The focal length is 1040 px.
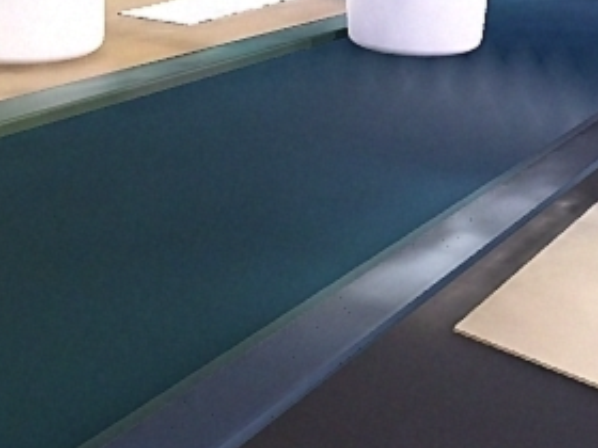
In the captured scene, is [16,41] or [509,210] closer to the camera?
[509,210]

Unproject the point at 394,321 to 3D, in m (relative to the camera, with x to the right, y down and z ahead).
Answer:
(0.048, 0.048, 0.524)

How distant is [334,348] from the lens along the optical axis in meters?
0.491

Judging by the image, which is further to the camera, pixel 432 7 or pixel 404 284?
pixel 432 7

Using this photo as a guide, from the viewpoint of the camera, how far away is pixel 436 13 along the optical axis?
3.468 ft

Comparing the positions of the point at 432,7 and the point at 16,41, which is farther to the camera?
the point at 432,7

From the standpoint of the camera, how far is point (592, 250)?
60.4 cm

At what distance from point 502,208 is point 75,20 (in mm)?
514

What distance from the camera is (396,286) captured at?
1.807ft

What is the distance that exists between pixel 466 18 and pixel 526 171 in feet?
1.307

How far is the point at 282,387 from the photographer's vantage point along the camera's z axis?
461 mm

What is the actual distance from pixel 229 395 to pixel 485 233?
22.3 cm

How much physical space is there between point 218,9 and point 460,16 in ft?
1.068

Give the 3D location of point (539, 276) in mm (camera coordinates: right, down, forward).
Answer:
(134, 30, 572)

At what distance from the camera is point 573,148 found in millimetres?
770

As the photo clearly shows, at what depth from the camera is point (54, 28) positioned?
0.986m

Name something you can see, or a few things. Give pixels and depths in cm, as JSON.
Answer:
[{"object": "white paper sheet", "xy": [193, 7], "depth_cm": 126.2}]

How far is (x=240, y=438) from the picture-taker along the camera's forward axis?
0.433 m
